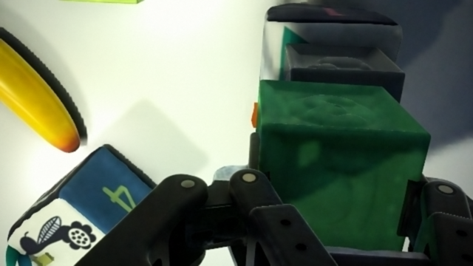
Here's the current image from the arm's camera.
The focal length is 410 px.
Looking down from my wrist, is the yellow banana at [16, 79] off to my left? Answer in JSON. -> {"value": true}
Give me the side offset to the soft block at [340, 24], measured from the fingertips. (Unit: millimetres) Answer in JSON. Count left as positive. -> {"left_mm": -22}
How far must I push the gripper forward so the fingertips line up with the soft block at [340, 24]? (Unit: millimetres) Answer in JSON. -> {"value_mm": 88}
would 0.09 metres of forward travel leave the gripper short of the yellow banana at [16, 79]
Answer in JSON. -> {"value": true}
